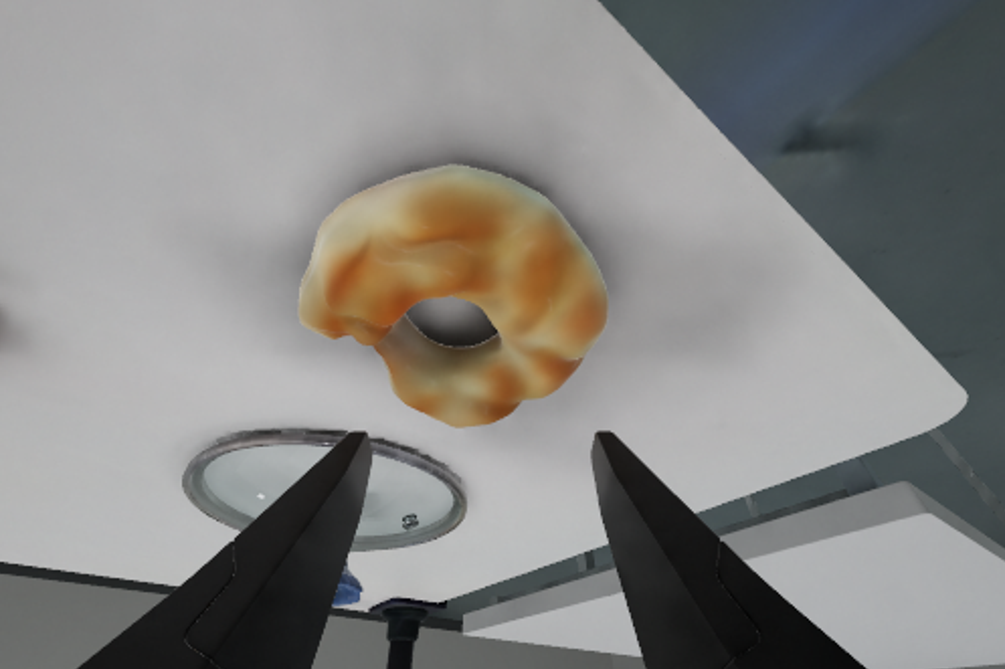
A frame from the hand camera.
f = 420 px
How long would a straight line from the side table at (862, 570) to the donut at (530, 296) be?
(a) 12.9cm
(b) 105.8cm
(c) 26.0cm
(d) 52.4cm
d

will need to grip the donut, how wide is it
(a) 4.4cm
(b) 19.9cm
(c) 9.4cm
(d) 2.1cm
c

